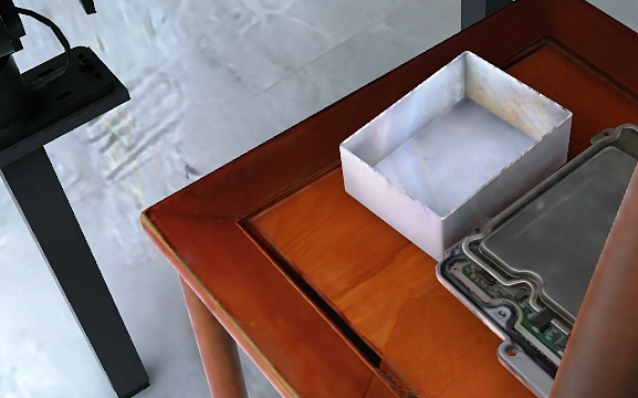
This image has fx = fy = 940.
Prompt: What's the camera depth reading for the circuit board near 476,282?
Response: 624 millimetres

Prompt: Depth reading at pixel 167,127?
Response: 1436 millimetres

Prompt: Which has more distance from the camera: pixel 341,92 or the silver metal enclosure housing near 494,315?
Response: pixel 341,92

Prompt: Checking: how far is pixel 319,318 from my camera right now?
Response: 646 millimetres

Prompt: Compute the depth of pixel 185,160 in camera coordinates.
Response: 1382 millimetres

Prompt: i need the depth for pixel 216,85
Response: 1490 millimetres

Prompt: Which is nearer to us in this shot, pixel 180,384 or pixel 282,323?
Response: pixel 282,323

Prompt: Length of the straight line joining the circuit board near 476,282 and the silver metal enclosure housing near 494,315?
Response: 29 millimetres

